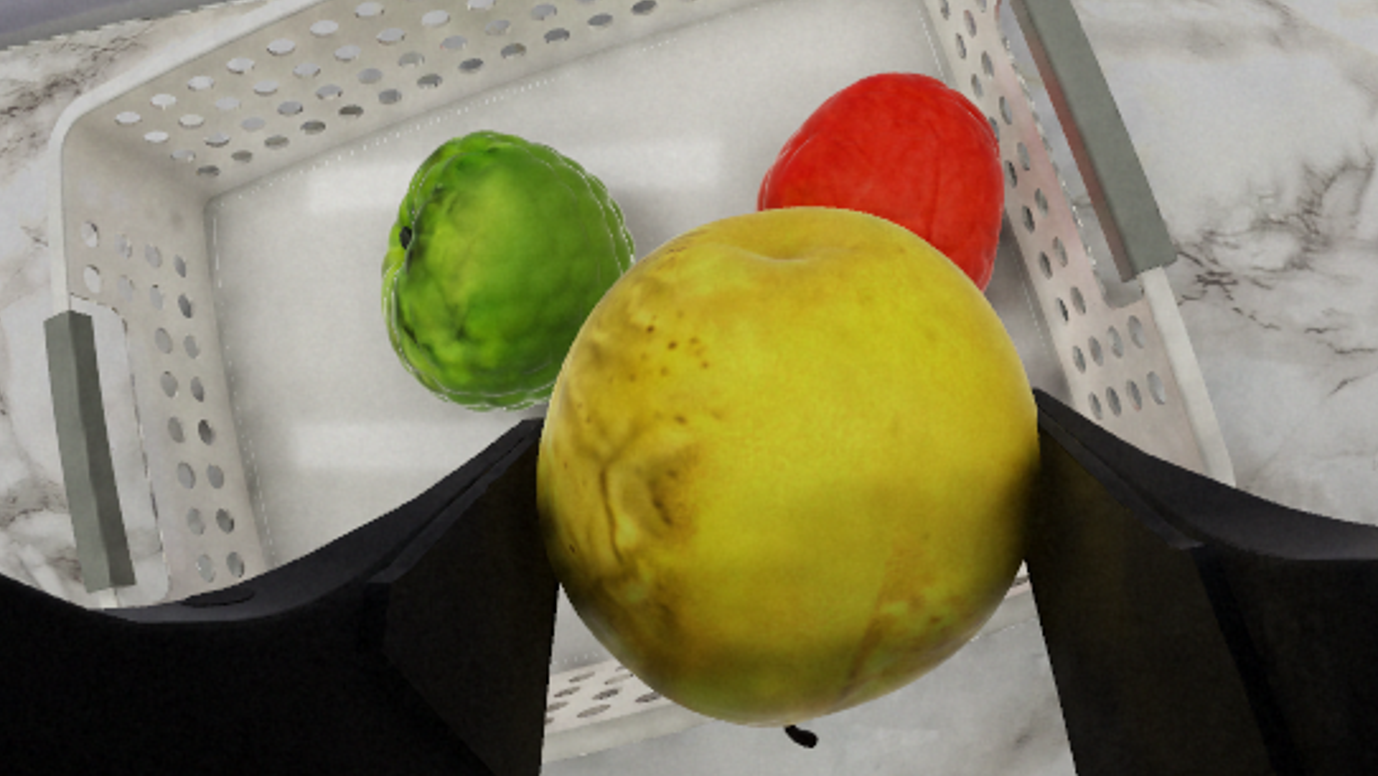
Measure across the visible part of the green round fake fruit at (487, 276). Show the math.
Actual size: about 7.2 cm
Opposite edges: (421, 383), (563, 155)
Size in the image = sqrt((563 - 421)^2 + (383 - 155)^2) = 269 px
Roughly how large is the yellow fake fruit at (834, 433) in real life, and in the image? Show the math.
Actual size: about 6.7 cm
Opposite edges: (569, 601), (1004, 326)
Size in the image = sqrt((1004 - 569)^2 + (601 - 326)^2) = 515 px
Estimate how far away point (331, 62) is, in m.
0.258
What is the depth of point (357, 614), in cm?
7.9
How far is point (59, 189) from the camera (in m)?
0.219
